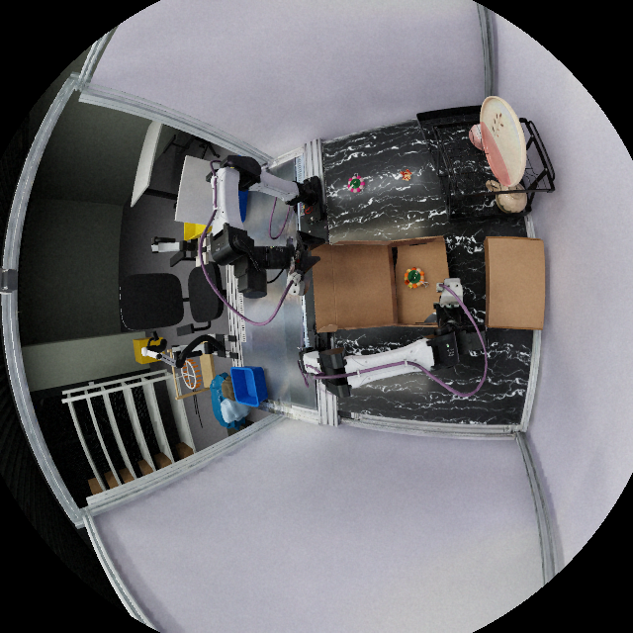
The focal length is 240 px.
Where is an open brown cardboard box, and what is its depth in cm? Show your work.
Pixel: (365, 281)
Edges: (379, 240), (383, 326)
Size in pixels = sqrt((383 - 379)^2 + (326 - 240)^2) = 86 px
Real size ≈ 25.8 cm
Distance from the camera = focal length * real size / size in pixels = 240 * 25.8 / 86 = 72.0 cm
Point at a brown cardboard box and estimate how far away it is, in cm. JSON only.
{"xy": [513, 286], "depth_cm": 52.1}
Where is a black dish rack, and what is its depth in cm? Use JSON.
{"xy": [463, 110], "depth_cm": 50.0}
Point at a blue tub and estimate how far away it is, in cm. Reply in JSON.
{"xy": [248, 379], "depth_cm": 117.6}
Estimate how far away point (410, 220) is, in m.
0.72
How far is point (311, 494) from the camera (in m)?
0.57
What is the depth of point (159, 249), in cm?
123.1
